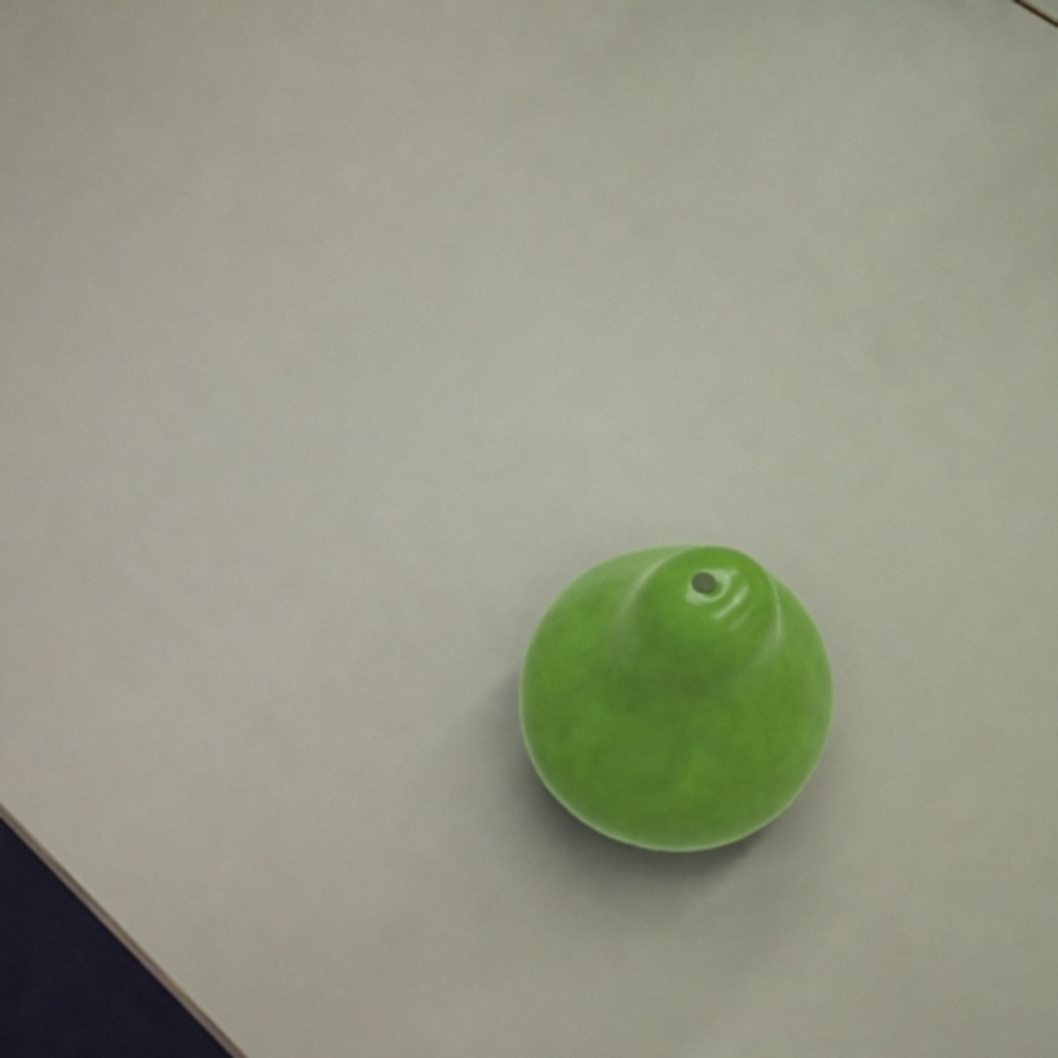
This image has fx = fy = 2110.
the green pear at 733,664 span across - 8 centimetres
depth at the green pear at 733,664 - 46 centimetres
